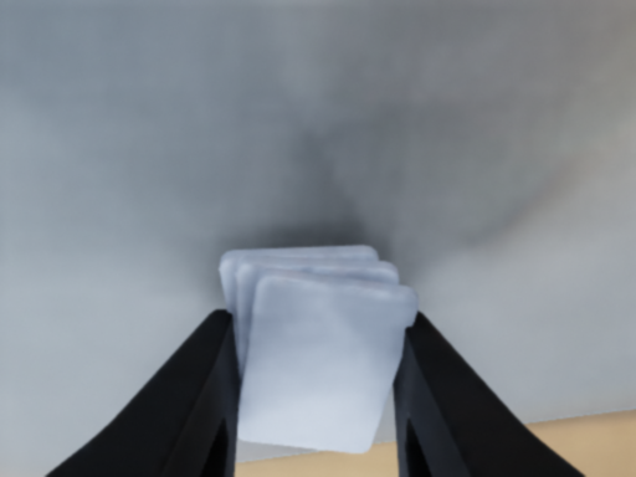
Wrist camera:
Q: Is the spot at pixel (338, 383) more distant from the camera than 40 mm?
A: yes
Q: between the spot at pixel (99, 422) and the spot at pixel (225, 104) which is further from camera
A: spot at pixel (99, 422)
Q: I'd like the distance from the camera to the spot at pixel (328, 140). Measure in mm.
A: 91
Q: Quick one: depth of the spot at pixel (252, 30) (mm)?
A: 82
